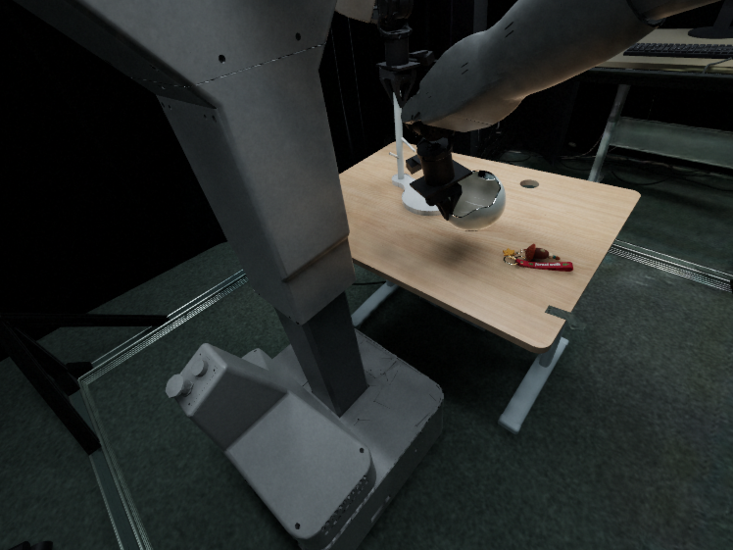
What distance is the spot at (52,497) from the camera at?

It's 113.2 centimeters away.

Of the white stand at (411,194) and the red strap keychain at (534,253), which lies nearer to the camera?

The red strap keychain is in front.

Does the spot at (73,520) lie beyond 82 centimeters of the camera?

yes

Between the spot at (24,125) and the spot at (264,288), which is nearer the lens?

The nearer one is the spot at (264,288).

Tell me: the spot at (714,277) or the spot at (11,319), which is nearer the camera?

The spot at (11,319) is the nearer one.

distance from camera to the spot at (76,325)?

I'd say 132.7 centimeters.

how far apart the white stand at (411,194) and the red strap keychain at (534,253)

Roughly 39.2 centimeters.

